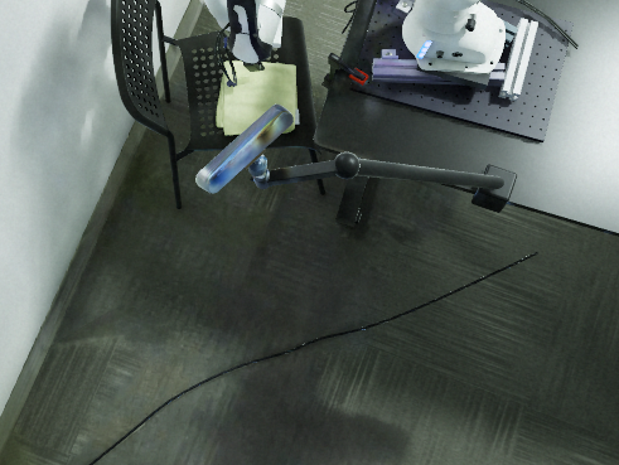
<question>How far does the point at (562, 110) sit from the point at (125, 151)?
1) 6.15 m 2) 2.87 m 3) 1.34 m 4) 0.63 m</question>
<answer>3)</answer>
<question>Order the point at (107, 146) and the point at (516, 88) by distance to the camera: which is closest?
1) the point at (107, 146) 2) the point at (516, 88)</question>
<answer>2)</answer>
<question>The point at (513, 195) and the point at (125, 151): how much farther off is the second one?
1) 0.10 m 2) 0.38 m 3) 0.20 m 4) 0.73 m</question>
<answer>4)</answer>
